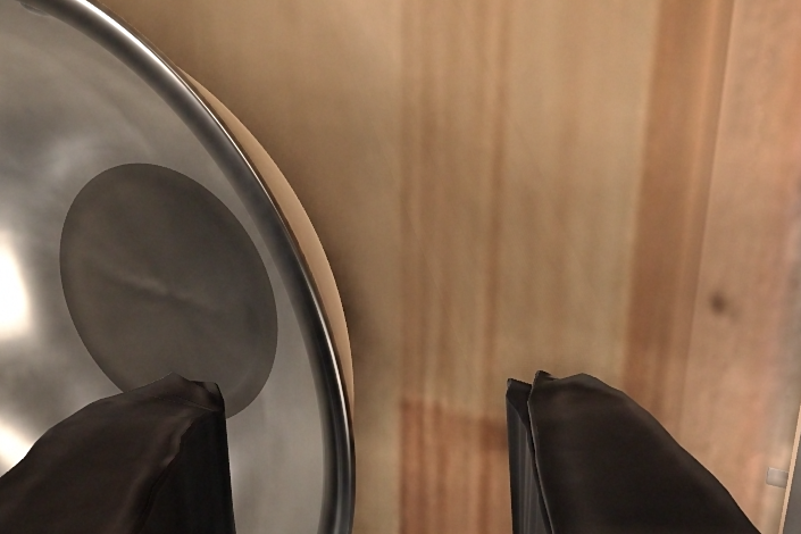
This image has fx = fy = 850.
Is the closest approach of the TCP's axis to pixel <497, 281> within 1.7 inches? Yes
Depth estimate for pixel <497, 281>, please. 4.2 inches
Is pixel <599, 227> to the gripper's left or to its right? Right
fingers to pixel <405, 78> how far 1.8 inches
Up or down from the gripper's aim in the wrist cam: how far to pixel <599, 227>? 0.9 inches up
